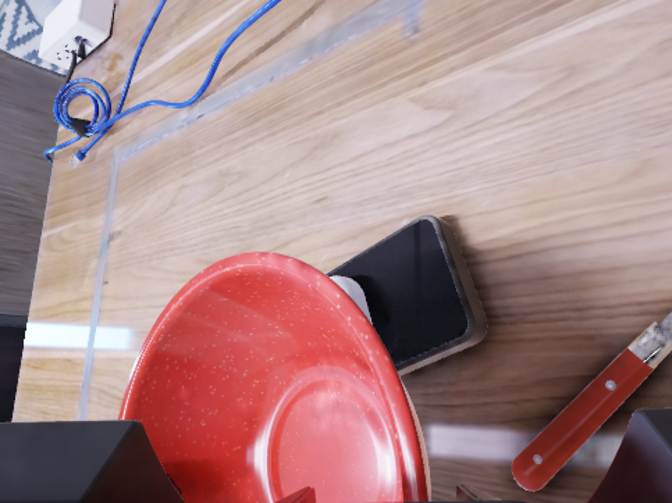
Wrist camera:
What distance separates the blue cable at <60, 106> from the camera? Answer in a sentence.
Answer: The blue cable at <60, 106> appears at a camera distance of 0.672 metres.
Pixel <505, 213> vs the white box at <59, 36>: is the first one nearer the camera? Reply YES or NO.
Answer: YES.
Depth reading at pixel <304, 63>? Answer in a sentence.
Answer: In camera coordinates, pixel <304, 63> has a depth of 0.431 metres.
distance camera pixel <118, 88>
Answer in a sentence.
Answer: The depth of pixel <118, 88> is 0.687 metres.
please estimate depth for pixel <80, 64>
Answer in a sentence.
Answer: From the viewpoint of this photo, pixel <80, 64> is 0.807 metres away.
Find the depth of pixel <110, 25>. Answer in a sentence.
Answer: The depth at pixel <110, 25> is 0.738 metres.
Of pixel <52, 24> and pixel <6, 380>, which one is farther from the camera? Answer in a sentence.
Answer: From the camera's viewpoint, the farther of pixel <6, 380> and pixel <52, 24> is pixel <6, 380>.
Taking depth into account, what's the distance between the blue cable at <60, 106> and pixel <52, 24>? Answer in a sentence.
Answer: The blue cable at <60, 106> and pixel <52, 24> are 0.198 metres apart.
